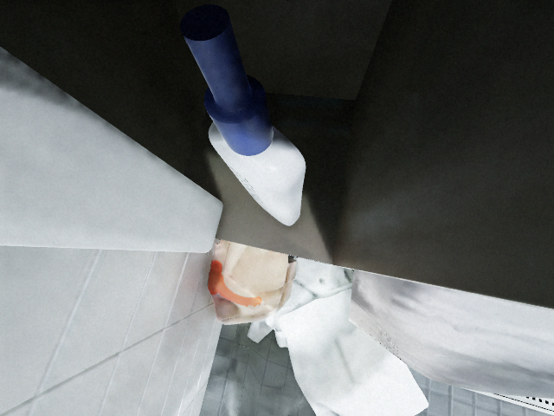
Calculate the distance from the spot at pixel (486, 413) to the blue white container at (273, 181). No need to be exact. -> My estimate is 78 cm.
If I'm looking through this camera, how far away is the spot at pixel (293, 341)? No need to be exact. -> Approximately 48 cm.
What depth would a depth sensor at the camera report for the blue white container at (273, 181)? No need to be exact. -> Its depth is about 8 cm.
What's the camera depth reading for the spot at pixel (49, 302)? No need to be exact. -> I'd say 15 cm.
